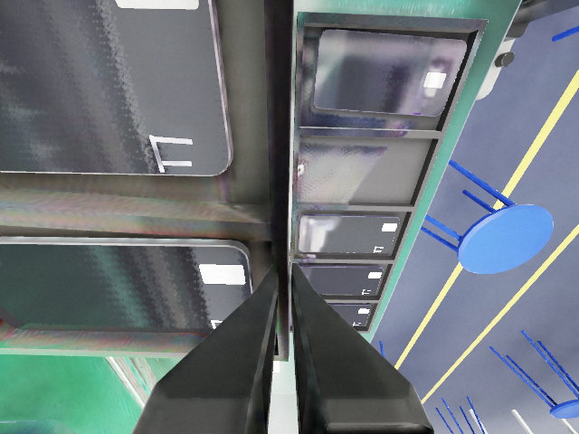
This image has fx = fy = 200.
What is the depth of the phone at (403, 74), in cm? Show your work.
Physical size: about 16.2 cm
Endpoints: (316, 68), (454, 79)
Size in pixels = sqrt((454 - 316)^2 + (79 - 68)^2) = 138 px
Distance from the camera = focal length * physical size / size in pixels = 200 * 16.2 / 138 = 23.5 cm
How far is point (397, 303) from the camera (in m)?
1.617
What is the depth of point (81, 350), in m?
0.132
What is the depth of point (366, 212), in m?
0.332
